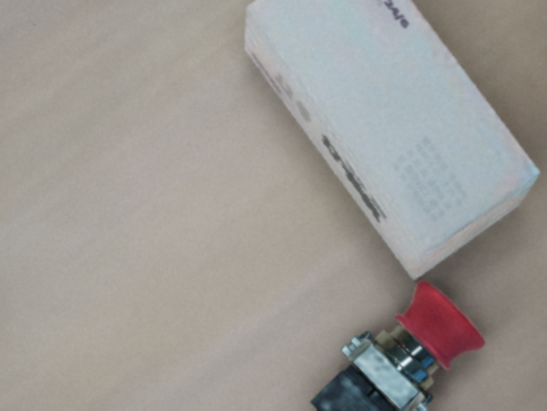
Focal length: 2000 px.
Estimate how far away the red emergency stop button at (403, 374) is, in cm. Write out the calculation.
True size ≈ 3.8 cm
Opposite edges: (363, 334), (430, 401)
Apparent size = √((430 − 363)² + (401 − 334)²) = 95 px
Depth = focal length × true size / apparent size = 2000 × 3.8 / 95 = 80.0 cm
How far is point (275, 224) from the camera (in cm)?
85.8
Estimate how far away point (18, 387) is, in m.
0.841
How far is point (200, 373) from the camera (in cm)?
84.1
